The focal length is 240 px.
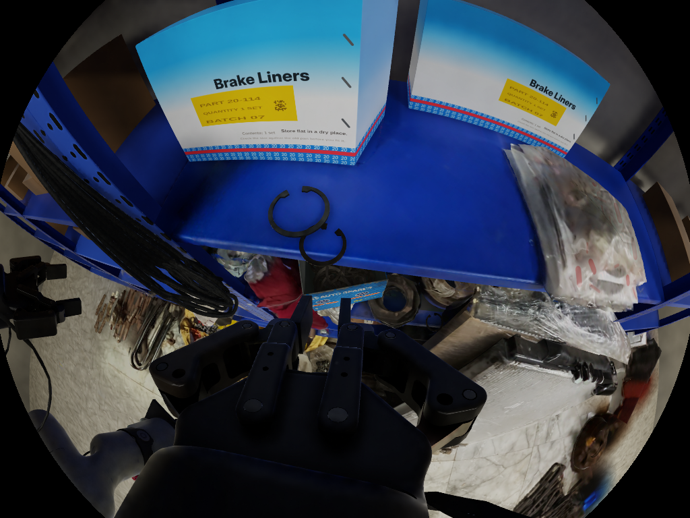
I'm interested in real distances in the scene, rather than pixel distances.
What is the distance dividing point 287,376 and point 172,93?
31.2 cm

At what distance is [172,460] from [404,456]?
0.187 feet

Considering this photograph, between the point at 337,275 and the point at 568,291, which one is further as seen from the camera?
the point at 337,275

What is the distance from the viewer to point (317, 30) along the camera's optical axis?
0.135 metres

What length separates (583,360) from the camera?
1.227 feet

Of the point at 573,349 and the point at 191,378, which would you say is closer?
the point at 191,378

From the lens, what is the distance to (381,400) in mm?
73

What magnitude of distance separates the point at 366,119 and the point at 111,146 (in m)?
0.541

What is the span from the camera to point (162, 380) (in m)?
0.066

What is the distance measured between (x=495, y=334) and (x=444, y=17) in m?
0.576

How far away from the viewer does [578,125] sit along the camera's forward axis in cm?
23.7

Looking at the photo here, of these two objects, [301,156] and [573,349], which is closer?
[301,156]

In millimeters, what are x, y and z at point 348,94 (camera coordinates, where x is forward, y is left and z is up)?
(192, -3, 154)

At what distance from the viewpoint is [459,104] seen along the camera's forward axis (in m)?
0.301

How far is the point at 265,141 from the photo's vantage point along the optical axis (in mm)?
255

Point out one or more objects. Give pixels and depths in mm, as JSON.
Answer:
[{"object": "large circlip", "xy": [326, 214], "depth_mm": 243}]

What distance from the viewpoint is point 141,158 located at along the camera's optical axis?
0.307 m

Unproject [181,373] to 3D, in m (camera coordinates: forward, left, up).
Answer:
(0.073, 0.064, -0.045)
